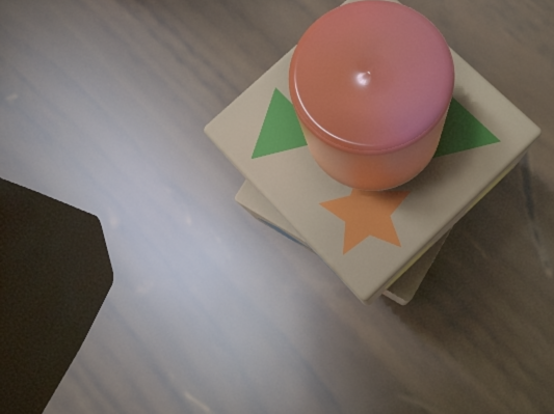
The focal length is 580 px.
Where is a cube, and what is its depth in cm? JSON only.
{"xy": [257, 129], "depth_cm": 11.9}
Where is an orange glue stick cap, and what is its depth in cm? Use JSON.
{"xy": [372, 64], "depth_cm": 9.3}
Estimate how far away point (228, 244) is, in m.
0.165
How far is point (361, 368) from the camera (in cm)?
15.5
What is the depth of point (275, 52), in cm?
17.6
